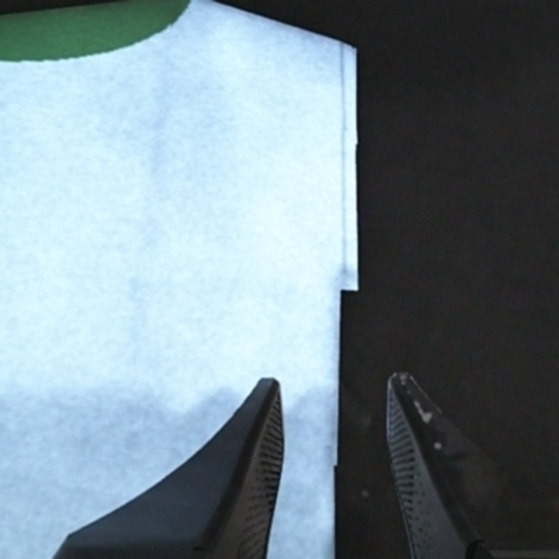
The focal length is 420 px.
Can you see if the surface at (x=25, y=348) is left of the fingertips? (Y/N)
Y

In the wrist cam, what up/down offset separates the end effector's pointing axis from the surface at (x=317, y=25)? Answer in a sentence.
Nudge it 12.4 centimetres up.

left shift needed to align gripper with the surface at (x=112, y=201)? (Y/N)
Y

Determine if the end effector, advanced 10 centimetres along its pointing direction, would still be short of the surface at (x=112, y=201). (Y/N)
N

Tell me whether the surface at (x=112, y=201) is above or below the gripper axis in the wrist view, and how far. Tell me briefly.
Target offset 4.9 centimetres up.

How much lateral travel brings the tool tip in line with the surface at (x=317, y=25)? Answer in a sentence.
It comes to 0.8 centimetres to the left.

